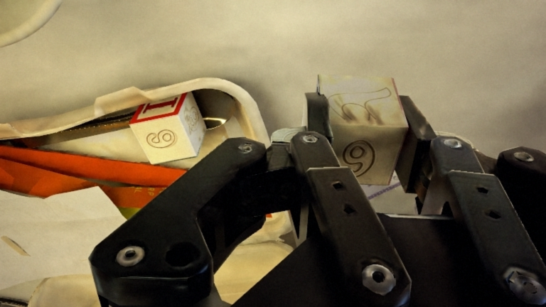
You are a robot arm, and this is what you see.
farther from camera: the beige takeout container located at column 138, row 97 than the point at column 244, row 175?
yes
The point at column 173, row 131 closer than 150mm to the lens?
no
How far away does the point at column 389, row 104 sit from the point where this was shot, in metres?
0.151m
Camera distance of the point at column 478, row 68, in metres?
0.251m
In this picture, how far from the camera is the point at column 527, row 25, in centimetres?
23.2cm
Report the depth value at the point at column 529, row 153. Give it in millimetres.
119mm
